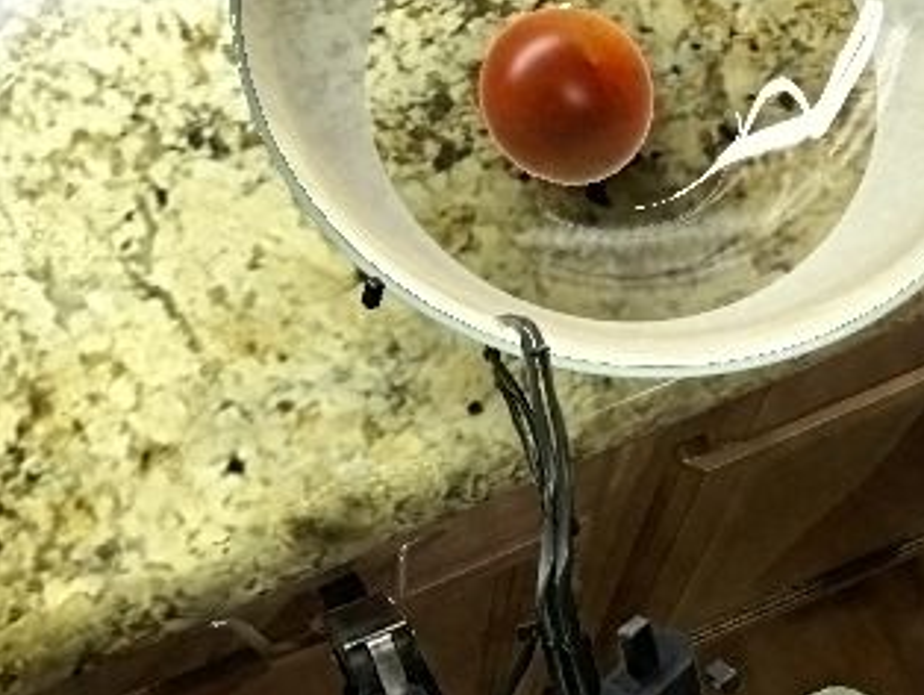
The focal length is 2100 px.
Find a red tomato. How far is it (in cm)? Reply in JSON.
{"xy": [551, 92], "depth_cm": 77.7}
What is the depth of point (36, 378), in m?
0.803
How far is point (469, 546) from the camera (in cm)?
96.4
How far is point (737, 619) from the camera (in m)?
1.565
